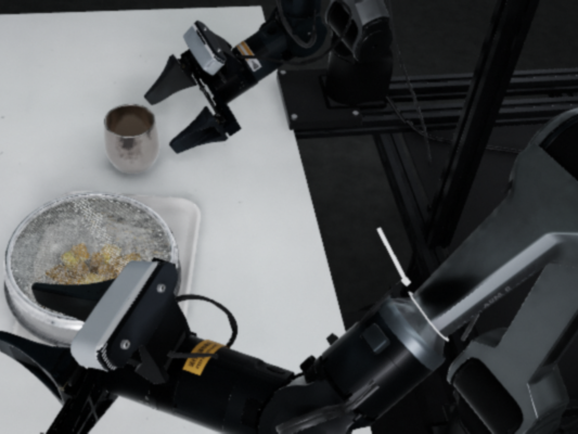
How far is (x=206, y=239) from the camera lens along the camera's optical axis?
0.997 metres

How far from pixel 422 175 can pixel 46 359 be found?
2.387 feet

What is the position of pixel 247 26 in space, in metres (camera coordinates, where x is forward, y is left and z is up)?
(1.312, 0.071, 0.326)

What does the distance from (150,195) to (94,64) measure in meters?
0.311

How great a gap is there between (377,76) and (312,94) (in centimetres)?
10.6

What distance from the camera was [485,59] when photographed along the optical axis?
0.830 metres

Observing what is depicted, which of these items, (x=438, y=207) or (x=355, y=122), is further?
(x=355, y=122)

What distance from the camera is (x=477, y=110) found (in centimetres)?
85.9

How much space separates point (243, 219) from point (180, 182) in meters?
0.109

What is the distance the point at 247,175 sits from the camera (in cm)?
107.9

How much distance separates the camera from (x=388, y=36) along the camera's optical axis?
1068 mm

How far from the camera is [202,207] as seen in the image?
1.032m

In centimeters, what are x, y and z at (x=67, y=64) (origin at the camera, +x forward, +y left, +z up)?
(120.9, 34.9, 24.0)

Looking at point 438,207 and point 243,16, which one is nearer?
point 438,207

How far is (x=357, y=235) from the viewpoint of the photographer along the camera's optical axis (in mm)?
2007

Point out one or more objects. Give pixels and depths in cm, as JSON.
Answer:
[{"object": "silver sieve", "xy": [94, 203], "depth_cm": 95.2}, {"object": "silver cup", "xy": [135, 143], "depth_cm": 101.0}]

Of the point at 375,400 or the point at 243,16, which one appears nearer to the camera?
the point at 375,400

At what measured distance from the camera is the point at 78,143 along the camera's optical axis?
109.5 centimetres
